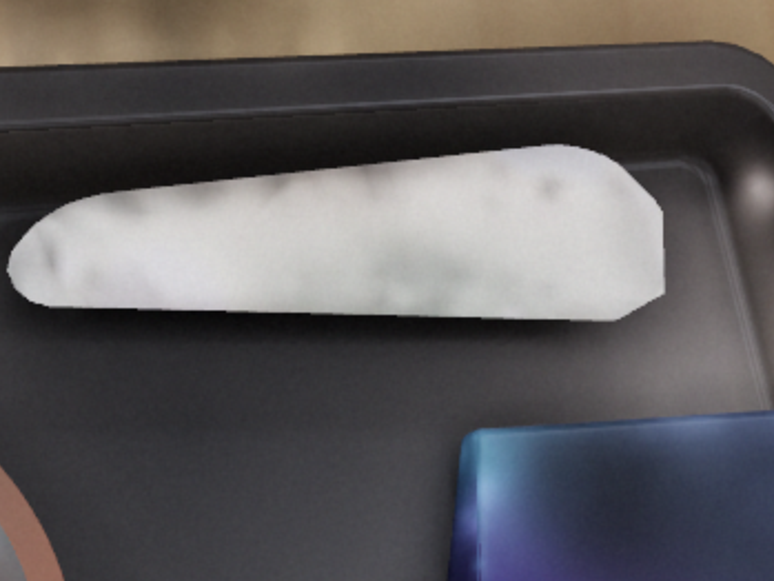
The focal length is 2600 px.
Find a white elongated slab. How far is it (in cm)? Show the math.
Pixel: (411, 225)
Edges: (334, 169), (334, 312)
Apparent size = 312 - 169 = 143 px
True size ≈ 2.6 cm
Depth = focal length · true size / apparent size = 2600 · 2.6 / 143 = 47.3 cm
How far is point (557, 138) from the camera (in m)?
0.502
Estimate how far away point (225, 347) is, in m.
0.454
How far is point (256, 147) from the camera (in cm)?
45.6
